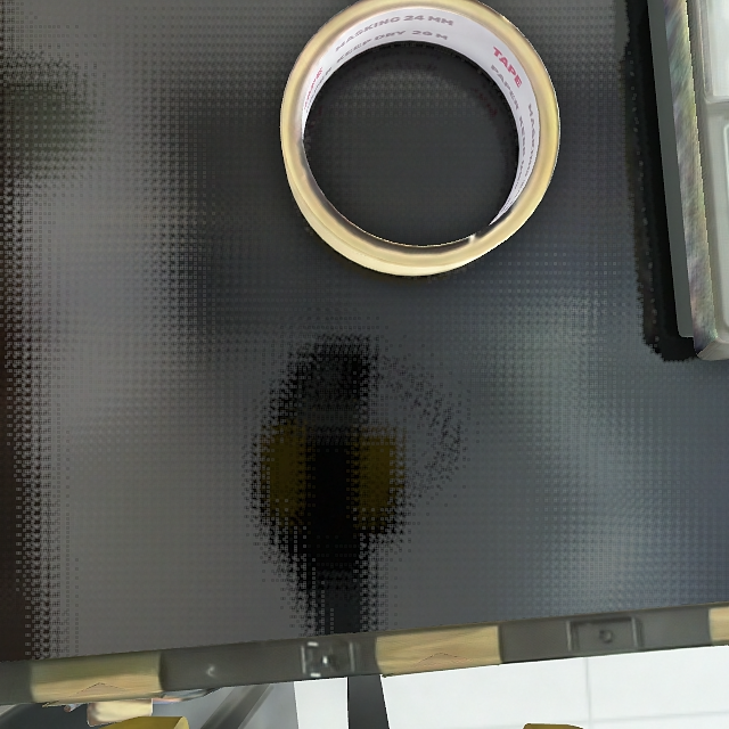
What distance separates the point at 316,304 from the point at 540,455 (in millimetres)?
96

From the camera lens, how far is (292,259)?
29.6 cm

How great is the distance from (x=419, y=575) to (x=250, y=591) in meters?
0.060

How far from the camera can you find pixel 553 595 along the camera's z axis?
0.298m

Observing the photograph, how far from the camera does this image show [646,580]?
29.9 centimetres

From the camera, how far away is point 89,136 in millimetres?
293

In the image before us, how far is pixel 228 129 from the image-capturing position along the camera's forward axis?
11.62 inches

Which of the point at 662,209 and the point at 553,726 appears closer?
the point at 553,726

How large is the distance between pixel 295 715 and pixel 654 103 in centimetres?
96.1

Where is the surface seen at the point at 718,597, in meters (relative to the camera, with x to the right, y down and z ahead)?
(0.127, 0.084, 0.300)

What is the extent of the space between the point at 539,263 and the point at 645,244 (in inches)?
1.54

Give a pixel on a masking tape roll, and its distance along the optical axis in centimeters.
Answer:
(532, 117), 27.8 centimeters

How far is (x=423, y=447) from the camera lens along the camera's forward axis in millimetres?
297

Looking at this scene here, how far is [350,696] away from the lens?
1007mm

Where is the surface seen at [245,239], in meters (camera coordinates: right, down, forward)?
(-0.042, -0.044, 0.295)

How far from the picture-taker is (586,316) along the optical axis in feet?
0.984

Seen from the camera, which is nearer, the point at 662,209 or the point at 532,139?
the point at 532,139

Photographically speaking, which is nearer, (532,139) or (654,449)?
(532,139)
